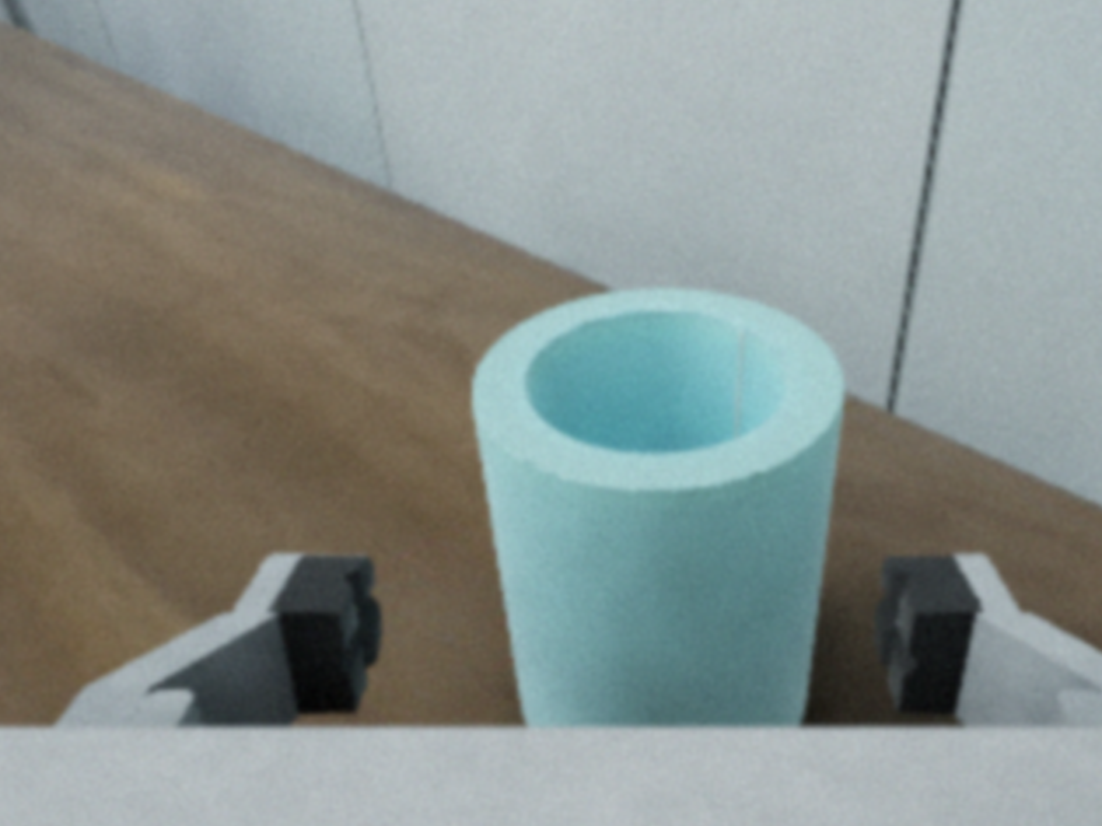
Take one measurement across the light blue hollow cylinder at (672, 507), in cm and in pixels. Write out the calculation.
Real size ≈ 5.7 cm
Endpoints: (489, 507), (829, 507)
Size in pixels = 829 − 489 = 340 px
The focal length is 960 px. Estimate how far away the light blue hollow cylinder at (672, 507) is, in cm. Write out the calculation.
Distance from the camera = focal length × real size ÷ size in pixels = 960 × 5.7 ÷ 340 = 16.1 cm
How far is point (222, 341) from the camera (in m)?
0.339
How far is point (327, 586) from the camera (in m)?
0.135
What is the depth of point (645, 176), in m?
0.437
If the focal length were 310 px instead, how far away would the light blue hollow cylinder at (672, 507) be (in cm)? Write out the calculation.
Distance from the camera = focal length × real size ÷ size in pixels = 310 × 5.7 ÷ 340 = 5.2 cm
